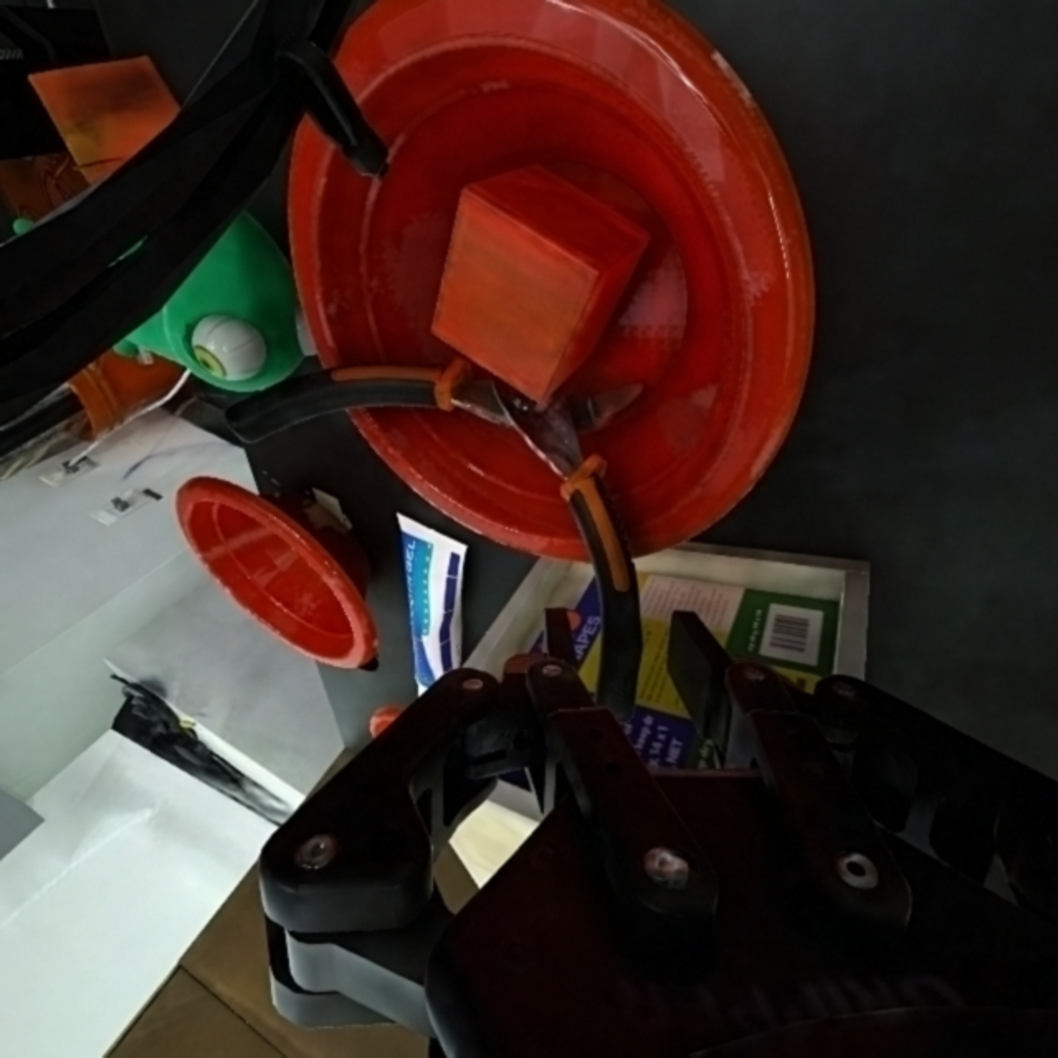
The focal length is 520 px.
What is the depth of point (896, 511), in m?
0.191
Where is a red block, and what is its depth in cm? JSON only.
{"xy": [533, 260], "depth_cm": 14.7}
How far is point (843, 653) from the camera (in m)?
0.177
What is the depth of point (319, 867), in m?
0.071
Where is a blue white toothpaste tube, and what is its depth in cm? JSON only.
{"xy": [433, 567], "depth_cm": 32.8}
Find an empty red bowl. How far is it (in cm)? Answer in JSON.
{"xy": [326, 572], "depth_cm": 32.1}
